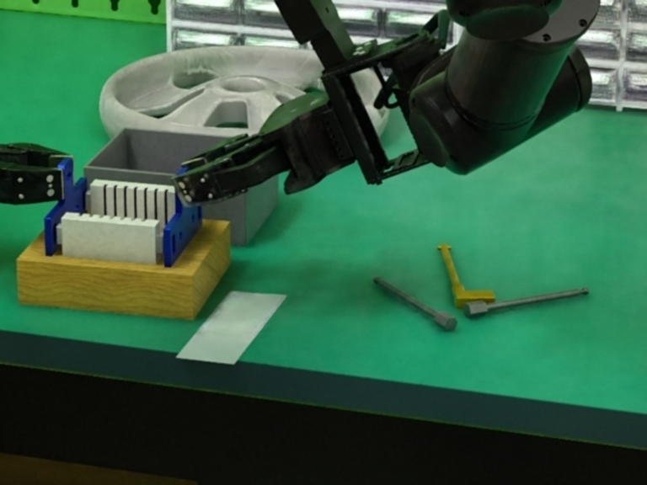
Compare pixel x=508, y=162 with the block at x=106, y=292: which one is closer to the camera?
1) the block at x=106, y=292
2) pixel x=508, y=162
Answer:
1
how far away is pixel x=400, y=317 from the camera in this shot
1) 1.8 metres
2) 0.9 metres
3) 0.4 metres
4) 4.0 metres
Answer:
1
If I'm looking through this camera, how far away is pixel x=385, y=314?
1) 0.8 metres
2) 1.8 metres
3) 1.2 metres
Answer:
2
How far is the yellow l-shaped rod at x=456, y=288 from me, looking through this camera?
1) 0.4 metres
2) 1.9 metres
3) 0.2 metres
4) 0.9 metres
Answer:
2
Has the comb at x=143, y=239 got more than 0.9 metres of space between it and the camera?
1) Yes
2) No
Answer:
1
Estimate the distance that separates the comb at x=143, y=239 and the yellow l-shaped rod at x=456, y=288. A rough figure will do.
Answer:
0.3 metres
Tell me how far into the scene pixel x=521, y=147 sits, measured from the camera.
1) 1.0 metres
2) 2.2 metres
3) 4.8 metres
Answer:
2
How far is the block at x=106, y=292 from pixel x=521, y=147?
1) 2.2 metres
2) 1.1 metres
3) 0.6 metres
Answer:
3
